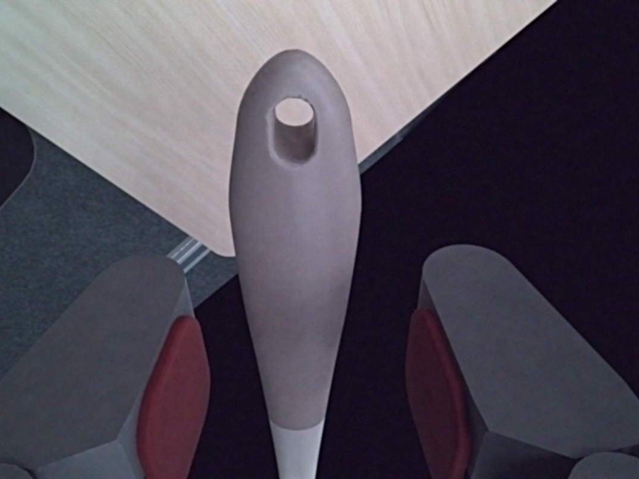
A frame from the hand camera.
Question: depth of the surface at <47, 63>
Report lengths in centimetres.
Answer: 34.0

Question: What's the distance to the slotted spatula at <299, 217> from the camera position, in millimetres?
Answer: 112

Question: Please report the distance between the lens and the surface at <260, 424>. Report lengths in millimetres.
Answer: 1390

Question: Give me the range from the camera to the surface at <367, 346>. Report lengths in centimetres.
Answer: 136.6

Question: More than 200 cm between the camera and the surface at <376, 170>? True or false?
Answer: false

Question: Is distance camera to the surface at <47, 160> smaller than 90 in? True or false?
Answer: true

